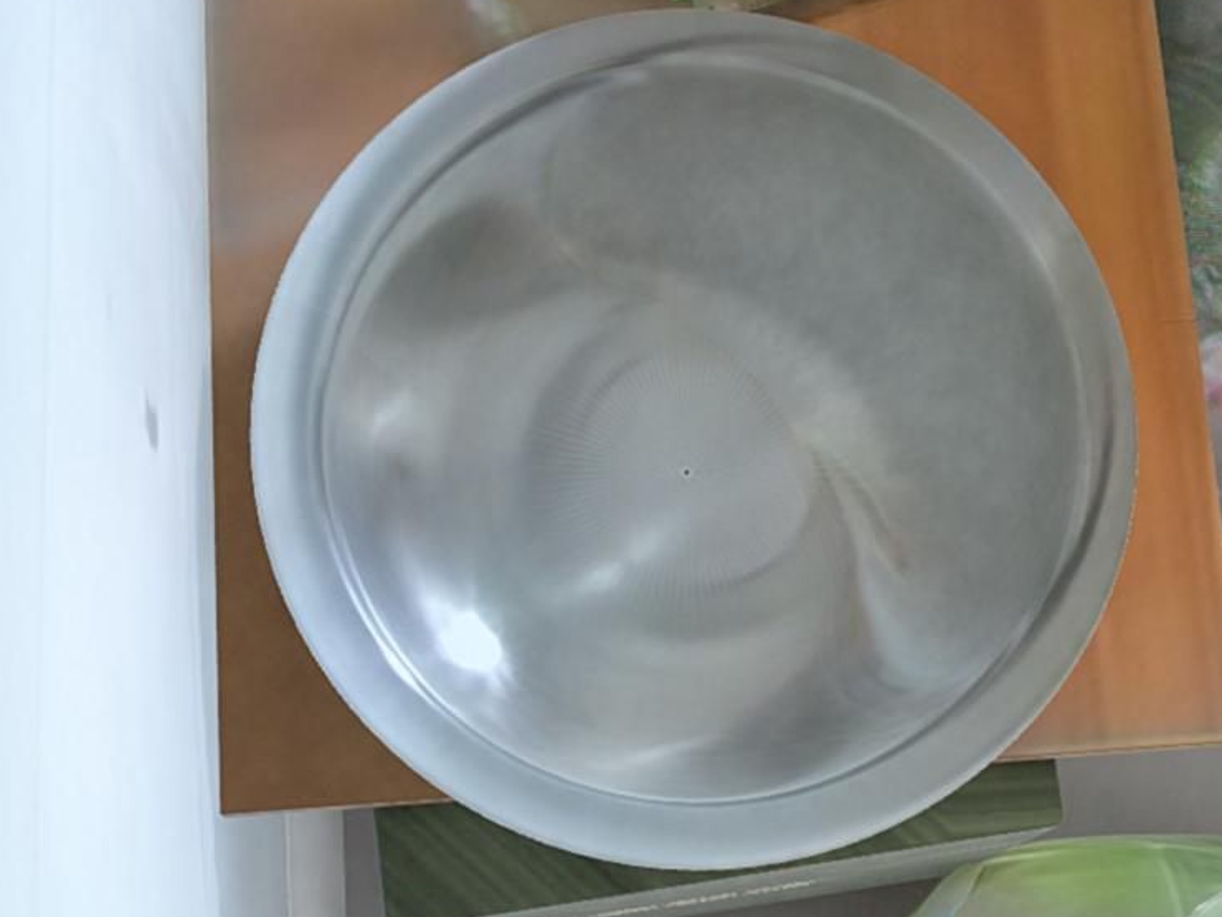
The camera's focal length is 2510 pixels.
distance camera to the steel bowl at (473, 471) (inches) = 41.8
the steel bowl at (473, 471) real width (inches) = 13.5
